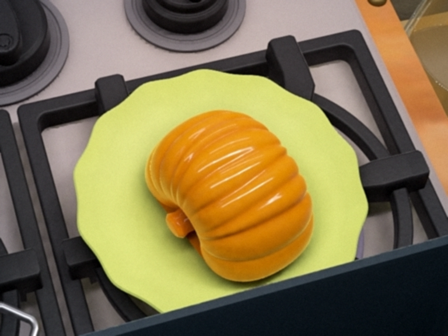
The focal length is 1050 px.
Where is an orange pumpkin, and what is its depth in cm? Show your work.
Location: (252, 210)
Edge pixels: (181, 123), (283, 267)
Size in the image = sqrt((283 - 181)^2 + (267 - 123)^2) = 176 px
Real size: about 6.1 cm
Depth = focal length * real size / size in the image = 1050 * 6.1 / 176 = 36.4 cm
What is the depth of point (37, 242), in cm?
38.6
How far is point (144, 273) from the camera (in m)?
0.362
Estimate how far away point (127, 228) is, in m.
0.371
